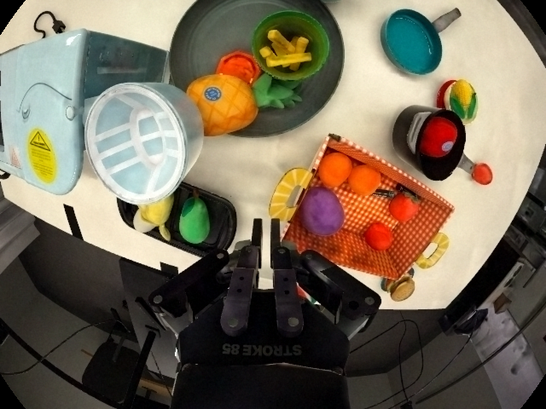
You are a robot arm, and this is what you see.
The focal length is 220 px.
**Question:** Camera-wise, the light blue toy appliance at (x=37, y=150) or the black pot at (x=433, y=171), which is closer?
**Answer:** The light blue toy appliance.

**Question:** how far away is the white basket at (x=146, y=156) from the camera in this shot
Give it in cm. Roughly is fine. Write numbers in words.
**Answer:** Twenty-one centimetres.

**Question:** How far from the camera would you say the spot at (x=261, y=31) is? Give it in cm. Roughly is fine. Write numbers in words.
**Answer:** Nineteen centimetres.

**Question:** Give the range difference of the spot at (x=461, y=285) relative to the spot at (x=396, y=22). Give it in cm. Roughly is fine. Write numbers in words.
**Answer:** Thirty-one centimetres.

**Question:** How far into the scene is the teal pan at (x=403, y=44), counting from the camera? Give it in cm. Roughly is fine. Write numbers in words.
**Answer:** Twenty-five centimetres.

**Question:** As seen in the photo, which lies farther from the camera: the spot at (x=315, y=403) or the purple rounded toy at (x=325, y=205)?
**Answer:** The purple rounded toy at (x=325, y=205).

